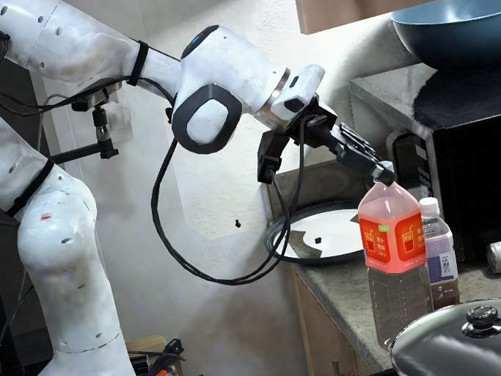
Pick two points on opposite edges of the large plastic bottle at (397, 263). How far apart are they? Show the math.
Real size ≈ 9.2 cm
Edge pixels: (367, 268), (426, 259)
Size in pixels = √((426 - 367)² + (268 - 259)²) = 60 px
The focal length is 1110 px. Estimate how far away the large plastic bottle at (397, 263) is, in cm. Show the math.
Depth = focal length · real size / size in pixels = 1110 · 9.2 / 60 = 170.2 cm
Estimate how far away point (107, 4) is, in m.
2.239
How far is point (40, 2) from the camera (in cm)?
154.0
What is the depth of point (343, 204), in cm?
243.4
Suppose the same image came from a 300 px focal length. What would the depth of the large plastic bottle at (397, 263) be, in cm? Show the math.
Depth = focal length · real size / size in pixels = 300 · 9.2 / 60 = 46.0 cm
